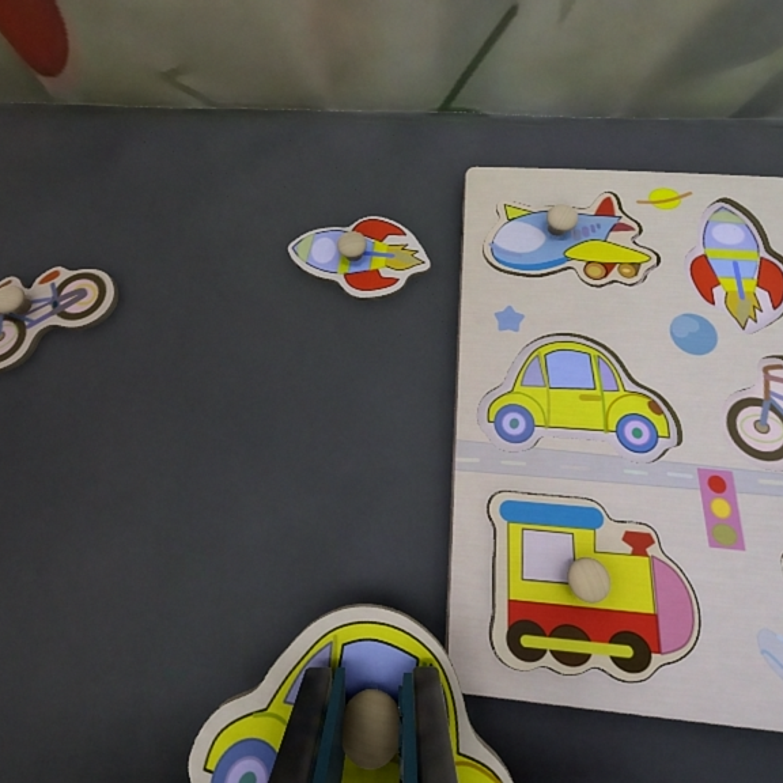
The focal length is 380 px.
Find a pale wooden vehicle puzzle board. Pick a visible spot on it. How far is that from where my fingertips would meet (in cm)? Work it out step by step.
Where the fingertips would meet: pixel (372, 708), depth ≈ 8.6 cm
Pale wooden vehicle puzzle board: pixel (778, 413), depth ≈ 14.9 cm
Ahead = object depth − fingertip depth = 14.9 − 8.6 = 6.3 cm
Right of the fingertips ≈ 15.7 cm
Down from the fingertips ≈ -6.3 cm
Straight-line distance = √(ahead² + right² + down²) = √(6.3² + 15.7² + (-6.3)²) = 18.1 cm
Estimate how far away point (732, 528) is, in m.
0.135
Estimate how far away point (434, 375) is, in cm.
16.4
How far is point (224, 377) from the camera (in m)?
0.166
